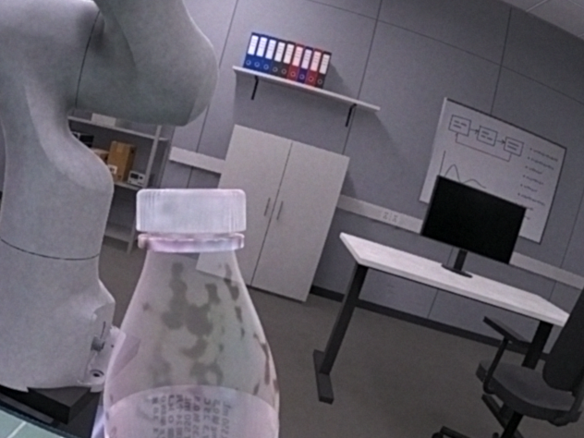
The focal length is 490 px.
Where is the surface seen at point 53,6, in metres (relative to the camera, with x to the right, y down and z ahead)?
(-0.205, -0.194, 0.371)

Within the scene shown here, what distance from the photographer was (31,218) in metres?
0.394

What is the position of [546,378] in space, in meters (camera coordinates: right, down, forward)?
(0.995, 0.578, 1.638)

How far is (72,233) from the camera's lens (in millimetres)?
414

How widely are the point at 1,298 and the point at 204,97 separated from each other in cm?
27.6

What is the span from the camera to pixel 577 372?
166.3 centimetres

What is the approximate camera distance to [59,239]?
1.335 feet

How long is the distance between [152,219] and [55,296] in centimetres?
35.0

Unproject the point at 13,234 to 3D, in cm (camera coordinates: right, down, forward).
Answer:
(-25.5, 1.3, 39.7)

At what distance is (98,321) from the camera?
486 mm

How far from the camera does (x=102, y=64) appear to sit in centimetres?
38.5

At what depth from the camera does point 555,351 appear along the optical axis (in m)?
1.601

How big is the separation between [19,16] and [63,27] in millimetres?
42

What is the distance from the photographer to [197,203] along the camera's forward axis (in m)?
0.126

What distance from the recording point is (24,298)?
0.403 metres
